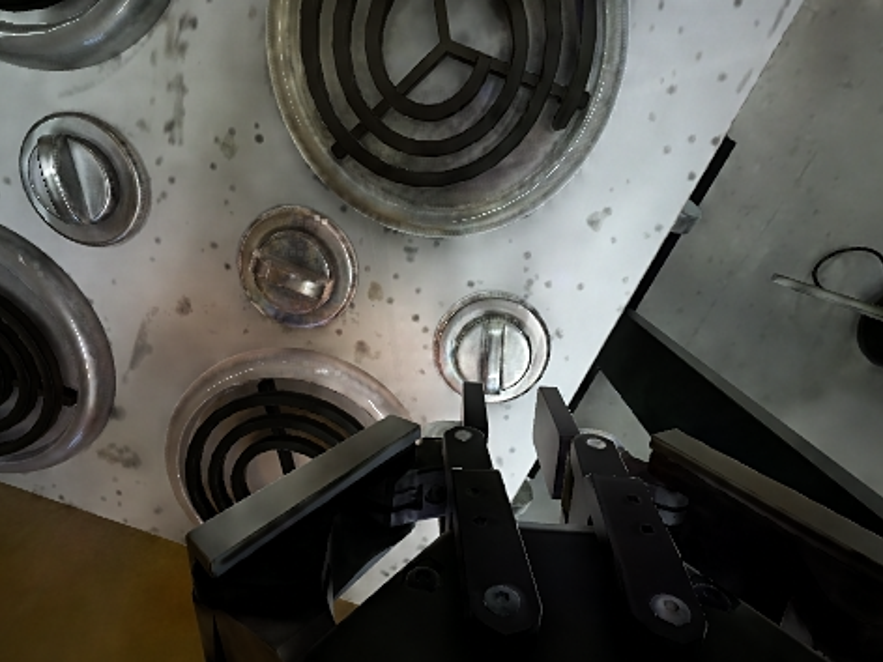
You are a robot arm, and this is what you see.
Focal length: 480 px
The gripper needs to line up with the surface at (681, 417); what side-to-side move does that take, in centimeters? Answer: To be in line with the surface at (681, 417), the fingertips should slide 19.0 centimeters right.
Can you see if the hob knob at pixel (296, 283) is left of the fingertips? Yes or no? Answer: yes
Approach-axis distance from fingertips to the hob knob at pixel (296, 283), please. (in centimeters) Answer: Depth-wise, along the approach, the hob knob at pixel (296, 283) lies in front of the fingers by 3.8 centimeters.
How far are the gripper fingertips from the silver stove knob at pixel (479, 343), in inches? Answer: The silver stove knob at pixel (479, 343) sits 1.9 inches from the gripper's fingertips.
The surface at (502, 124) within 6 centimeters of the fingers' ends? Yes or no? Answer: no
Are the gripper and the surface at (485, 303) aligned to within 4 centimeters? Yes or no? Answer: yes
